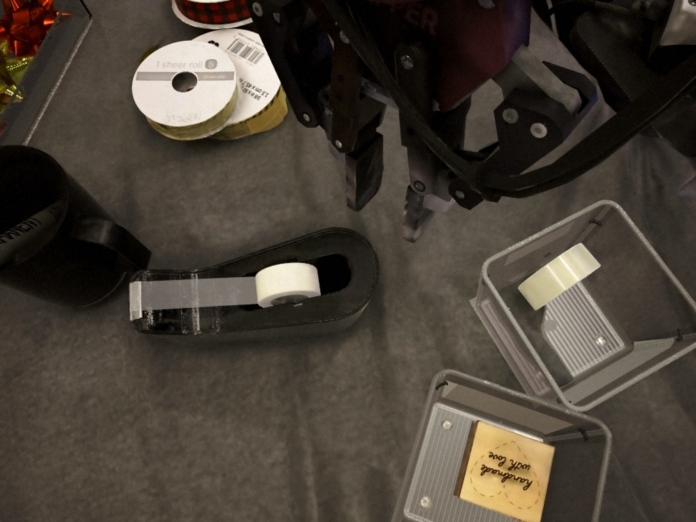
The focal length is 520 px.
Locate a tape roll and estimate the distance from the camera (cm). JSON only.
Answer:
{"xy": [547, 287], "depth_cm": 33.8}

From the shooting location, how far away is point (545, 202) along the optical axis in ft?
1.337

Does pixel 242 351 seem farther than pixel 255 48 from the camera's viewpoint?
No

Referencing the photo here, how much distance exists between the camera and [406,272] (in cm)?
39.6

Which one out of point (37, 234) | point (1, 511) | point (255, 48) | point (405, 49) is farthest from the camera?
point (255, 48)

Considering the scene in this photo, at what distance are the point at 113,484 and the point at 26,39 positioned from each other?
37.8 cm

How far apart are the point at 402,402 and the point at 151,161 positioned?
0.281 metres

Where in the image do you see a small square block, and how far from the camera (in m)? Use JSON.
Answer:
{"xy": [524, 468], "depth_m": 0.322}

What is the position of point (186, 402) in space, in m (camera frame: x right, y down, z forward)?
(-0.115, 0.101, 0.368)

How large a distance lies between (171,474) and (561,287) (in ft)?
0.943

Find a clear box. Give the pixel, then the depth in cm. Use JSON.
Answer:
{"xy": [641, 307], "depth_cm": 33.8}

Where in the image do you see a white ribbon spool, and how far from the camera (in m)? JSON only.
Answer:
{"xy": [159, 66], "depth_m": 0.414}

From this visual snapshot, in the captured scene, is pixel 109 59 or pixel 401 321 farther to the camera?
pixel 109 59

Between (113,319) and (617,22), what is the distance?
50.0 centimetres

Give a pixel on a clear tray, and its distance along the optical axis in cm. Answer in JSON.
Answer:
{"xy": [39, 79], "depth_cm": 44.0}

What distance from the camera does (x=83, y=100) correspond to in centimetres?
45.8

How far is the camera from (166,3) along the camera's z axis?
48.9 cm

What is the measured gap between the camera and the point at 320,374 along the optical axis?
372mm

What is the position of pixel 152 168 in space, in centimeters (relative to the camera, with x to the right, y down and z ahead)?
(-16.3, -7.7, 43.0)

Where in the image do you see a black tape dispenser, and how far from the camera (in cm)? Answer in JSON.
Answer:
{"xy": [223, 293], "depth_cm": 33.7}

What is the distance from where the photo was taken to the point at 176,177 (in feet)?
1.399

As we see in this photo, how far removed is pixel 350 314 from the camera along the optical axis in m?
0.322

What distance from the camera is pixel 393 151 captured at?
42.8cm
